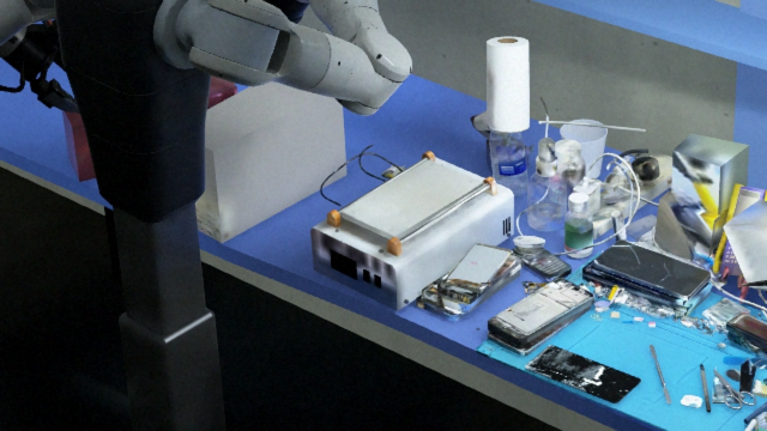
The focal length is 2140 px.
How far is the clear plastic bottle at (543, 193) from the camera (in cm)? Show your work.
Physical span ≈ 6.5 cm
Edge pixels: (527, 193), (566, 193)
Apparent span = 566 - 527 = 39 px
Depth = focal length * physical span / apparent span = 2140 * 6.5 / 39 = 356.7 cm
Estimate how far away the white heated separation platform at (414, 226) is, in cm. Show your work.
Physical span ≈ 30.6 cm
Edge pixels: (334, 280), (491, 177)
Apparent span = sqrt((491 - 334)^2 + (280 - 177)^2) = 188 px
Depth = focal length * physical span / apparent span = 2140 * 30.6 / 188 = 348.3 cm
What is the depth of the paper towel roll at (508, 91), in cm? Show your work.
Physical span ≈ 15.9 cm
Edge pixels: (508, 37), (508, 132)
Apparent span = 132 - 37 = 95 px
Depth = focal length * physical span / apparent span = 2140 * 15.9 / 95 = 358.2 cm
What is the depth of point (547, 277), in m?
3.412
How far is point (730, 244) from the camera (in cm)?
336.9
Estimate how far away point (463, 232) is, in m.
3.413
